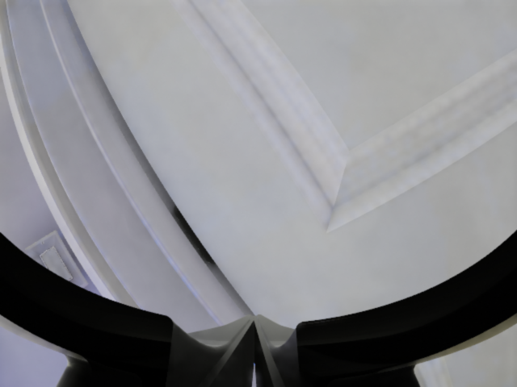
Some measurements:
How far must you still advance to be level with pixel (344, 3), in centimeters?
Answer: Roughly 15.0 centimeters ahead of the tips.
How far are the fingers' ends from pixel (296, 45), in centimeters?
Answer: My estimate: 21.0 centimeters.
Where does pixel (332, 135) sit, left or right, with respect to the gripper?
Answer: That's right.
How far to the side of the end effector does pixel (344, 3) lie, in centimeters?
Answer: I'd say 7.5 centimeters right.
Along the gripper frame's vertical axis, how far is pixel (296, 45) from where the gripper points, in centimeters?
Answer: Shift 12.9 centimeters up.
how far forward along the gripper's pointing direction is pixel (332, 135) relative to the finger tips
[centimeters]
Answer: 14.6 centimeters along the approach axis.
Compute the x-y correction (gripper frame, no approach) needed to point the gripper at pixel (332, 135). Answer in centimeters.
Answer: Go 6.4 centimeters right and 5.3 centimeters up.
